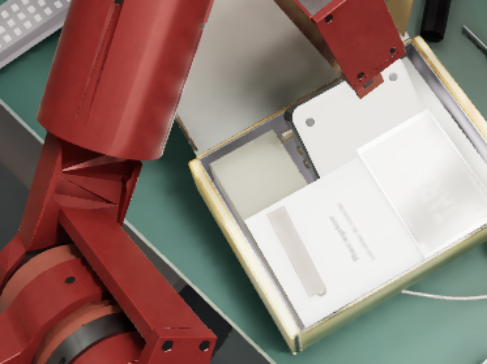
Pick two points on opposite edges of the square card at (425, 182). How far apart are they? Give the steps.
Actual size ~ 7.1 cm
Edges: (390, 205), (465, 157)
Size in pixels = sqrt((465 - 390)**2 + (205 - 157)**2) = 89 px
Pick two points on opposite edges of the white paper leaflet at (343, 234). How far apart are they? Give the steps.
Actual size ~ 10.3 cm
Edges: (275, 274), (390, 207)
Size in pixels = sqrt((390 - 275)**2 + (274 - 207)**2) = 133 px
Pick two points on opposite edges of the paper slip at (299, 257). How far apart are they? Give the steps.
Actual size ~ 7.2 cm
Edges: (275, 210), (317, 293)
Size in pixels = sqrt((317 - 275)**2 + (293 - 210)**2) = 93 px
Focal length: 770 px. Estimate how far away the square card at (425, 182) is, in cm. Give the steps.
Distance from the camera = focal length * actual size / size in pixels = 770 * 7.1 / 89 = 61.4 cm
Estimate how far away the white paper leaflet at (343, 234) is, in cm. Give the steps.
Distance from the camera = focal length * actual size / size in pixels = 770 * 10.3 / 133 = 59.6 cm
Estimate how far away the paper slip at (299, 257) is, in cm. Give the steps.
Distance from the camera = focal length * actual size / size in pixels = 770 * 7.2 / 93 = 59.6 cm
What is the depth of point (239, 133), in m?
0.612
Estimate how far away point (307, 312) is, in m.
0.577
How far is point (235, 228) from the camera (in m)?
0.585
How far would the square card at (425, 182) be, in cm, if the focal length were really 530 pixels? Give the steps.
Distance from the camera = focal length * actual size / size in pixels = 530 * 7.1 / 89 = 42.3 cm
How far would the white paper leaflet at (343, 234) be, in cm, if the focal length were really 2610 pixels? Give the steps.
Distance from the camera = focal length * actual size / size in pixels = 2610 * 10.3 / 133 = 202.1 cm
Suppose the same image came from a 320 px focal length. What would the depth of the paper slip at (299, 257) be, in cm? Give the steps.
Distance from the camera = focal length * actual size / size in pixels = 320 * 7.2 / 93 = 24.8 cm
